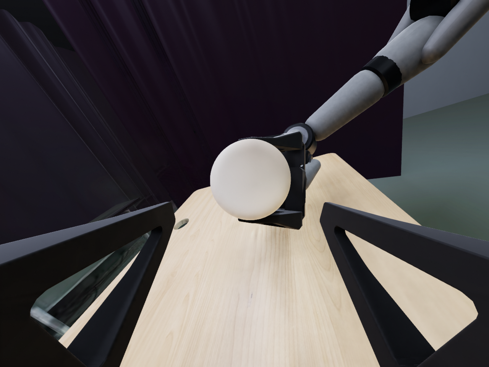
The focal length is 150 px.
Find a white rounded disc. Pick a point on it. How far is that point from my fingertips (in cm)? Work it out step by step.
Where the fingertips would meet: at (247, 211), depth ~ 9.3 cm
White rounded disc: at (255, 171), depth ~ 11.6 cm
Forward = object depth - fingertip depth = 11.6 - 9.3 = 2.3 cm
Right of the fingertips ~ 0.6 cm
Down from the fingertips ~ -2.6 cm
Total distance = sqrt(forward**2 + right**2 + down**2) = sqrt(2.3**2 + 0.6**2 + (-2.6)**2) = 3.5 cm
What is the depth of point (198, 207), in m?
0.54
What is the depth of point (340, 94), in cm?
26.9
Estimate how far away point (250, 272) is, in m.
0.25
